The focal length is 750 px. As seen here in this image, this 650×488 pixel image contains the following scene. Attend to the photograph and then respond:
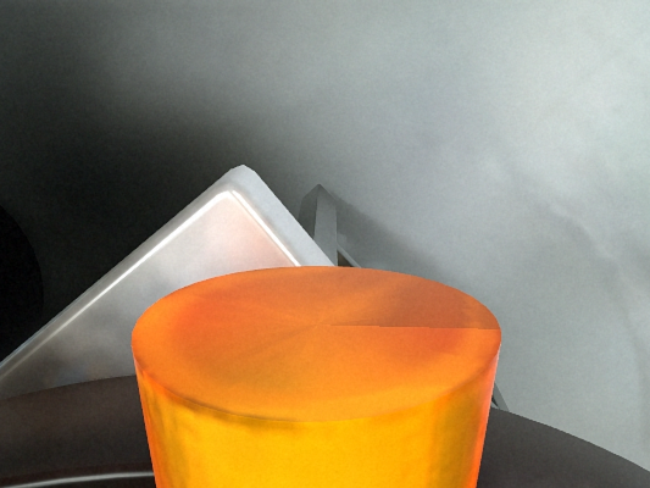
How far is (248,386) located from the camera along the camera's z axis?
7.8 cm

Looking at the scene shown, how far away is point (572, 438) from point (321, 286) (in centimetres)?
8.1

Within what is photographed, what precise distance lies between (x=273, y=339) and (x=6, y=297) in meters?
0.774

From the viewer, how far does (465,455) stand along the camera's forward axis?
84 millimetres

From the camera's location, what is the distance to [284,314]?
96 mm

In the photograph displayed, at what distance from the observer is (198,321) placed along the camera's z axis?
0.094 metres

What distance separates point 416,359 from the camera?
0.084 metres

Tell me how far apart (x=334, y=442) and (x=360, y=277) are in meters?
0.039

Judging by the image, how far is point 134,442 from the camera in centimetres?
12.8

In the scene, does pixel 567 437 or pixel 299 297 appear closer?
pixel 299 297

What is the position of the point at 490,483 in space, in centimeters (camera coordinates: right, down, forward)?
(2.8, 4.0, 12.5)

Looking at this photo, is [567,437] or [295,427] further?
[567,437]

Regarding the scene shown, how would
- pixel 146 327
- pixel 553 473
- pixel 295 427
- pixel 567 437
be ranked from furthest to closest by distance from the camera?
pixel 567 437 → pixel 553 473 → pixel 146 327 → pixel 295 427

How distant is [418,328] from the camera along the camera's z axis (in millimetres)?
92

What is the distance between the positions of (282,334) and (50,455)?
60 millimetres

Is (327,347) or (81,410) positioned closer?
(327,347)

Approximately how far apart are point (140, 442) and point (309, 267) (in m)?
0.044

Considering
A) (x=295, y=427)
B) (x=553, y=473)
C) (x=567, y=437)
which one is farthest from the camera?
(x=567, y=437)

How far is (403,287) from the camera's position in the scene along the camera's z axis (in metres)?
0.105

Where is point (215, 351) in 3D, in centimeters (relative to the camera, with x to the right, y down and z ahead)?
(-1.3, 1.2, 8.6)

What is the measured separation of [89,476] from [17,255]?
78.8 centimetres

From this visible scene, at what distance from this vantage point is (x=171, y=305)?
0.099m

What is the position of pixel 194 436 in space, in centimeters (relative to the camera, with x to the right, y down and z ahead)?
(-1.3, 2.0, 7.7)
